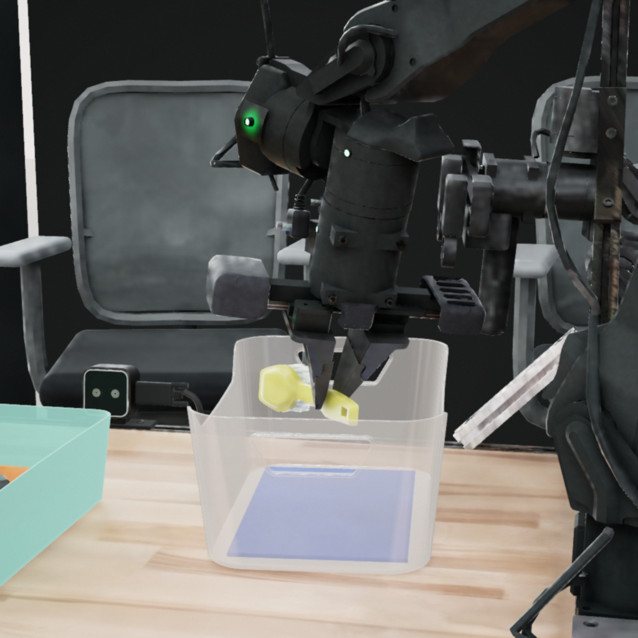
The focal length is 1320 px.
Q1. What's the distance to the point at <28, 339> from the camera position? Use cm.
A1. 277.3 centimetres.

Q2. What's the distance to the point at <201, 406> from the camera position? Use cm.
A2. 119.4 centimetres.

Q3. What's the distance to the point at <314, 304> from the camera position? Use cm.
A3. 86.2 centimetres.

Q4. What's the distance to the point at <574, 540> from the camera position? Use cm.
A4. 74.5 centimetres.

Q5. What's the distance to the point at <521, 583> from the camera position? Use cm.
A5. 84.1 centimetres.

Q6. What's the distance to the point at <324, 330> from the camera position? Use cm.
A6. 86.8 centimetres.

Q7. What's the z-distance of the point at <485, 265> from the camera? Use cm.
A7. 134.4 centimetres.

